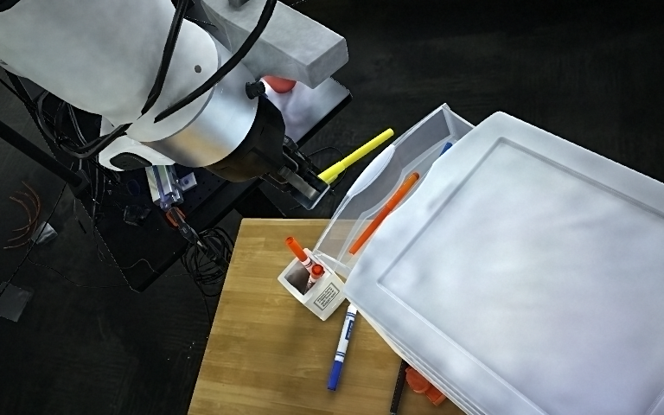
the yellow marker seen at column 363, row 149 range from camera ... 2ft
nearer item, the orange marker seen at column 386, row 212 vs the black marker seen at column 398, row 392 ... The orange marker
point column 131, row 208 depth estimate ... 4ft
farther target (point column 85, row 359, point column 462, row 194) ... Point column 85, row 359
